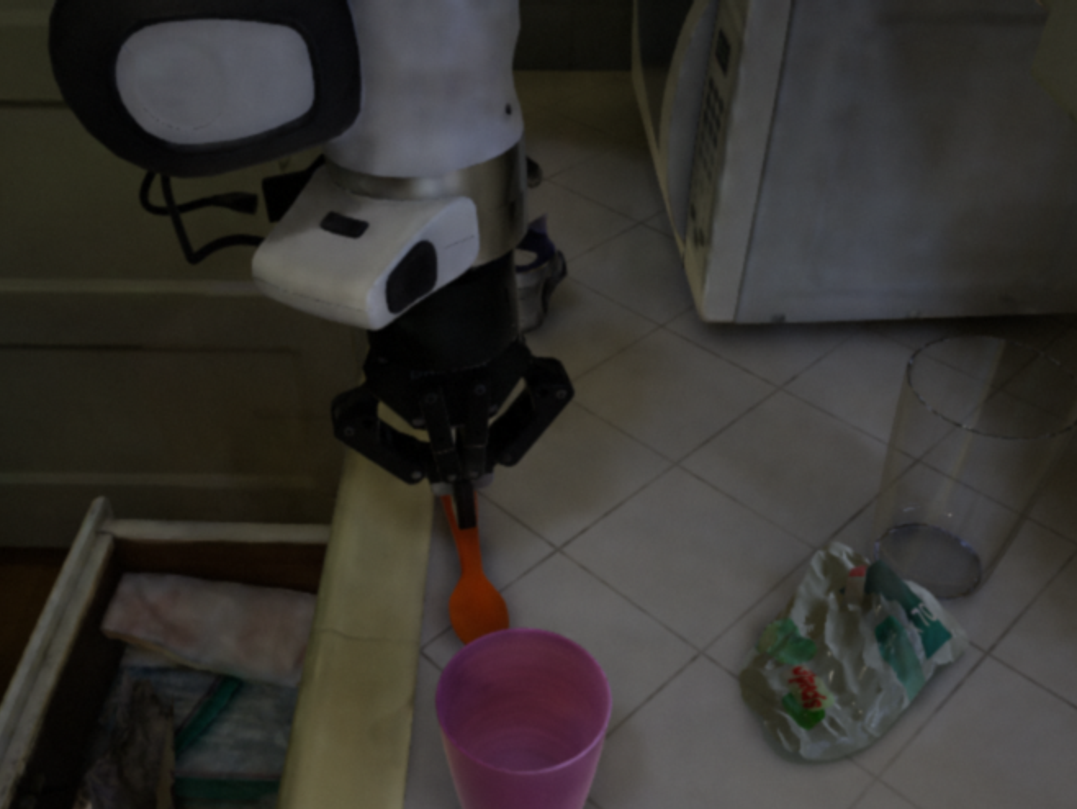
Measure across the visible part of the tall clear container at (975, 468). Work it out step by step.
Real size ≈ 8.0 cm
Opposite edges: (892, 424), (1035, 501)
Size in pixels = √((1035 - 892)² + (501 - 424)²) = 162 px
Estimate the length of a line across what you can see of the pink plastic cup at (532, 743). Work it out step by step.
Real size ≈ 7.2 cm
Opposite edges: (438, 720), (598, 760)
Size in pixels = √((598 - 438)² + (760 - 720)²) = 165 px
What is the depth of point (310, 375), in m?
1.622
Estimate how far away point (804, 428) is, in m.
0.718
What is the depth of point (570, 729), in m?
0.505
